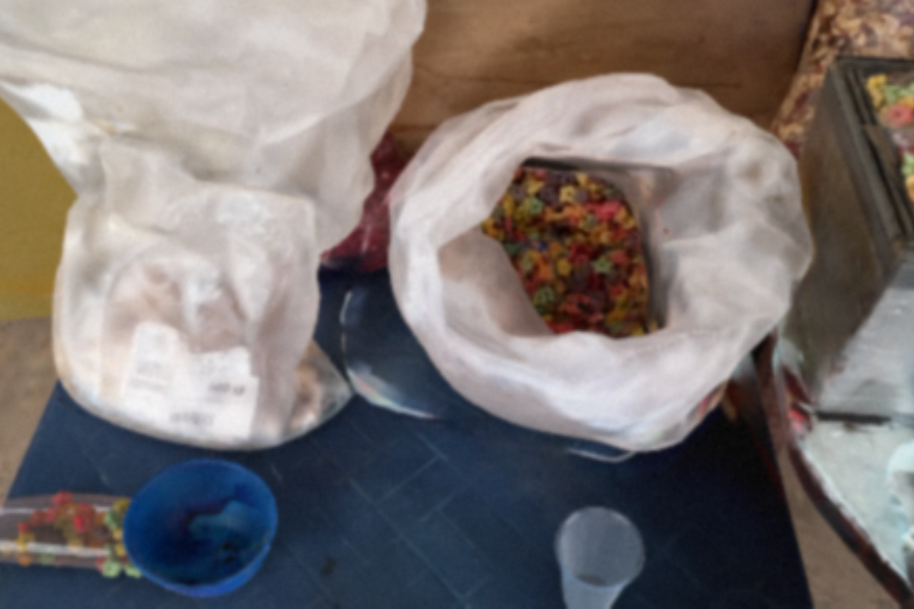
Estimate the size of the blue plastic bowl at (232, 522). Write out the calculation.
True size ≈ 12.0 cm
Edge pixels: (169, 588), (231, 463)
Size in the image = √((231 − 169)² + (588 − 463)²) = 140 px
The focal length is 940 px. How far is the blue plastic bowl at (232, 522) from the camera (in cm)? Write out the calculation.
Depth = focal length × true size / size in the image = 940 × 12.0 / 140 = 80.6 cm
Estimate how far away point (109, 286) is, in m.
0.878
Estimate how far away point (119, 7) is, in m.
0.734
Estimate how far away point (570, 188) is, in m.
1.061
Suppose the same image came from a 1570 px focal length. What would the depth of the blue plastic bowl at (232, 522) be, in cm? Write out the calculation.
Depth = focal length × true size / size in the image = 1570 × 12.0 / 140 = 134.6 cm
